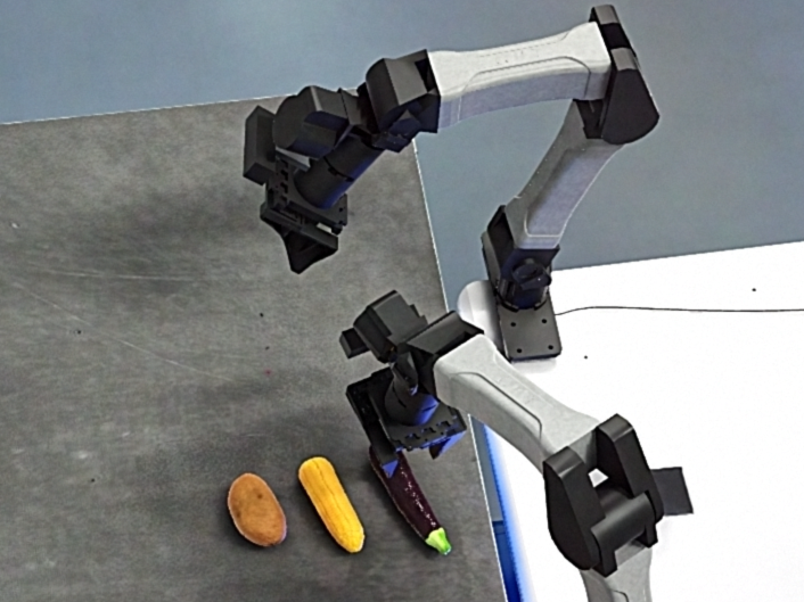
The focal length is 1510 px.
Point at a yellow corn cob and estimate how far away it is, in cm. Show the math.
Pixel: (321, 478)
Edge pixels: (309, 459), (355, 551)
Apparent span = sqrt((355 - 309)**2 + (551 - 459)**2) = 103 px
Physical span ~ 12.8 cm
Depth = focal length * physical span / apparent span = 1510 * 12.8 / 103 = 187.7 cm
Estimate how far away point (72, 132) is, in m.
2.138
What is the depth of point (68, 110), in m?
3.121
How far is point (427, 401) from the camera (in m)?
1.625
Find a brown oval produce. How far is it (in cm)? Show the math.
Pixel: (245, 504)
Edge pixels: (238, 478), (272, 545)
Apparent span = sqrt((272 - 238)**2 + (545 - 478)**2) = 75 px
Physical span ~ 9.2 cm
Depth = focal length * physical span / apparent span = 1510 * 9.2 / 75 = 185.2 cm
